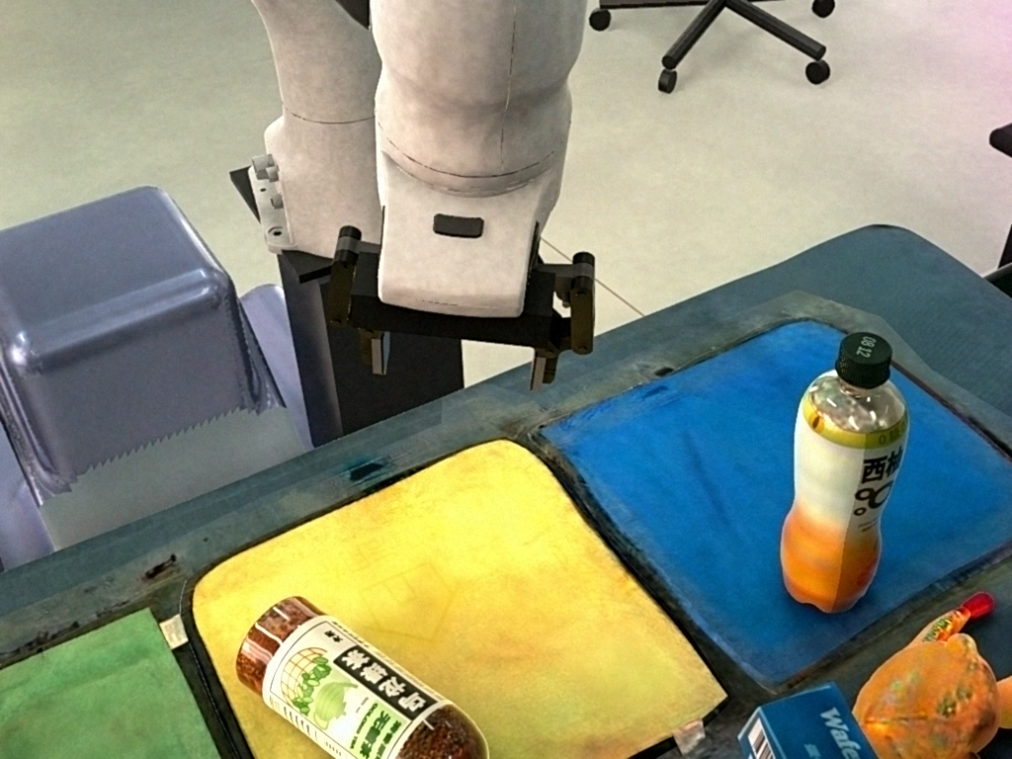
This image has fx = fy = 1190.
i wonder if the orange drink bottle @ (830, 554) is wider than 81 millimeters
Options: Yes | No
No
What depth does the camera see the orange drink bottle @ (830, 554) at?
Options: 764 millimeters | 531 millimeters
764 millimeters
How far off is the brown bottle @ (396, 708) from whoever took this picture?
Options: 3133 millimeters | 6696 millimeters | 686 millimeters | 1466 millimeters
686 millimeters
